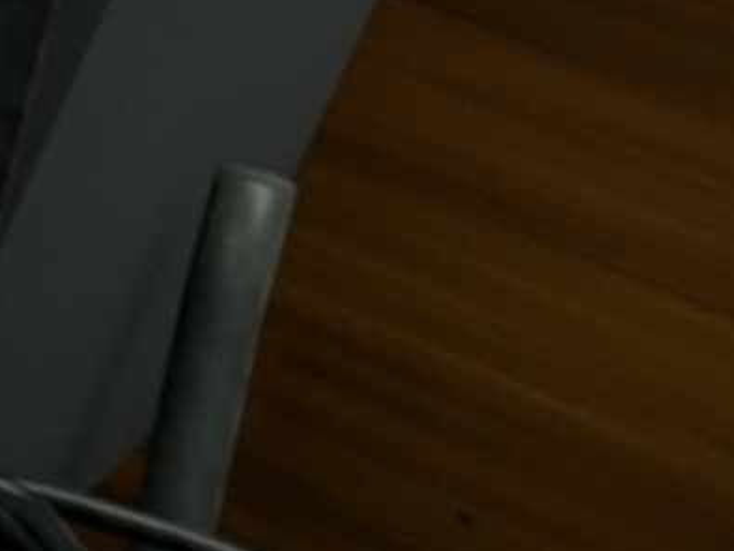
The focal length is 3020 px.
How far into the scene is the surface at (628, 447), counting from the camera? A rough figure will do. Roughly 149 cm.
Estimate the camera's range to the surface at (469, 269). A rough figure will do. Roughly 153 cm.
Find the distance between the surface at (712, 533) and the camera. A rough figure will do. Roughly 146 cm.
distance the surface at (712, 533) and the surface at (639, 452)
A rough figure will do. Roughly 5 cm.
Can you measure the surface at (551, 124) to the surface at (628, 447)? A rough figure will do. Roughly 17 cm.
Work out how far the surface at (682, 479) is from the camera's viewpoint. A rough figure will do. Roughly 147 cm.
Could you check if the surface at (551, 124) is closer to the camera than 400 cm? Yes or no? Yes.
